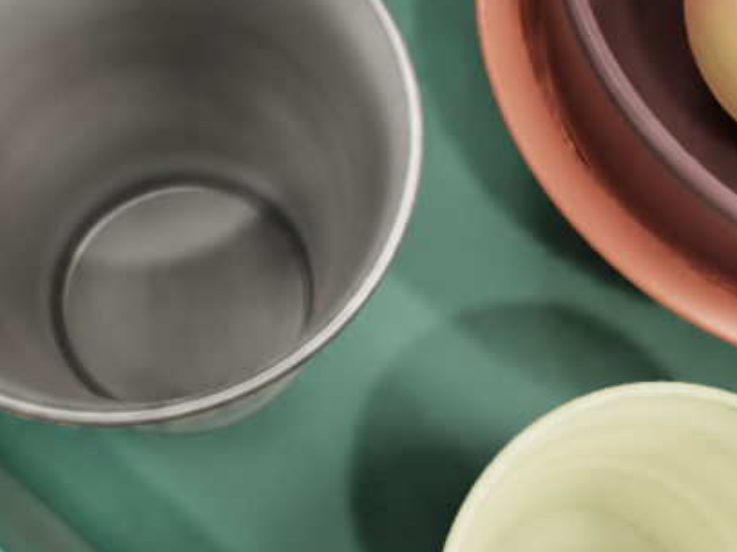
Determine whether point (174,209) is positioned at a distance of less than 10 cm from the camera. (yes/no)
No.
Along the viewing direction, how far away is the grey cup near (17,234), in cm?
18.8
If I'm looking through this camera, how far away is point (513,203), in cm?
23.8
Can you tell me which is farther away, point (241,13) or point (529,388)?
point (529,388)
